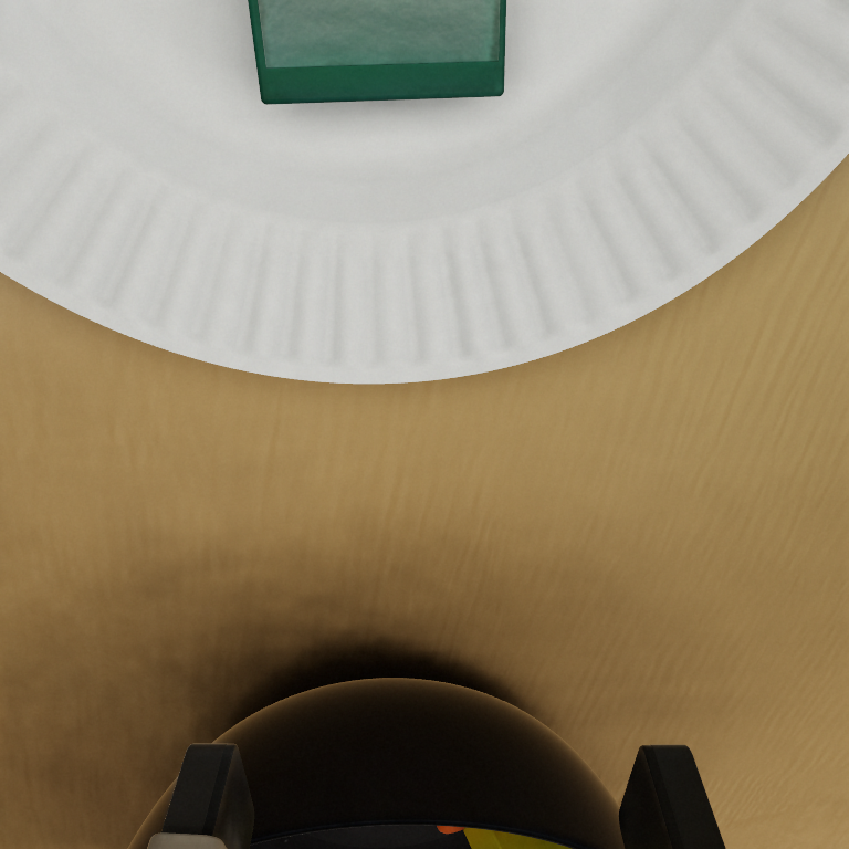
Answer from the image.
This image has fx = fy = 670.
Please say if the surface at x=745, y=674 is on the left or right of the tool. right
How much do the fingers need to go left or right to get in line with the surface at x=595, y=106? A rough figure will do. right by 3 centimetres
How far ahead along the tool axis is the surface at x=745, y=674 from the TCP? A rough figure will do. approx. 9 centimetres
Sideways, where's the surface at x=247, y=510 compared to the fingertips? A rough figure will do. left by 5 centimetres
Project the fingertip-to-surface at x=247, y=510 vector onto the approach axis: how long is it? A rough figure will do. approx. 8 centimetres
Forward distance along the gripper's axis, fingertips to the surface at x=595, y=106? A rough figure will do. approx. 9 centimetres
